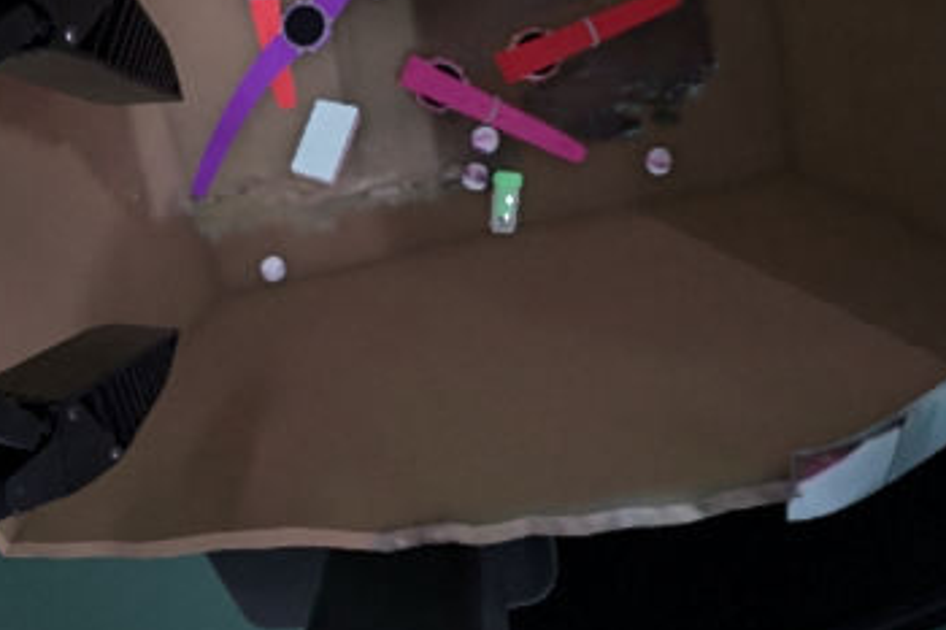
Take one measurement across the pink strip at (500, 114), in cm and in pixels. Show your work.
True size ~ 14.1 cm
Edge pixels: (405, 67), (583, 156)
Size in pixels = sqrt((583 - 405)**2 + (156 - 67)**2) = 199 px
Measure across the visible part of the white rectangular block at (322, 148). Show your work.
True size ~ 5.8 cm
Edge pixels: (311, 180), (340, 104)
Size in pixels = sqrt((340 - 311)**2 + (180 - 104)**2) = 81 px
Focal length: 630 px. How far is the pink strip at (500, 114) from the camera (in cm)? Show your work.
Distance from the camera = focal length * true size / size in pixels = 630 * 14.1 / 199 = 44.6 cm
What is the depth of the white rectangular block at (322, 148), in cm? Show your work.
Distance from the camera = focal length * true size / size in pixels = 630 * 5.8 / 81 = 45.1 cm
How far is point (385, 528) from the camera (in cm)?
19.1
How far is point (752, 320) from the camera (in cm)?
24.3
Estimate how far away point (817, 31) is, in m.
0.326
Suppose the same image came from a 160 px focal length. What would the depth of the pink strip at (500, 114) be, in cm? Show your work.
Distance from the camera = focal length * true size / size in pixels = 160 * 14.1 / 199 = 11.3 cm
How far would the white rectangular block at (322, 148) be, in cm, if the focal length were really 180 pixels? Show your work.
Distance from the camera = focal length * true size / size in pixels = 180 * 5.8 / 81 = 12.9 cm
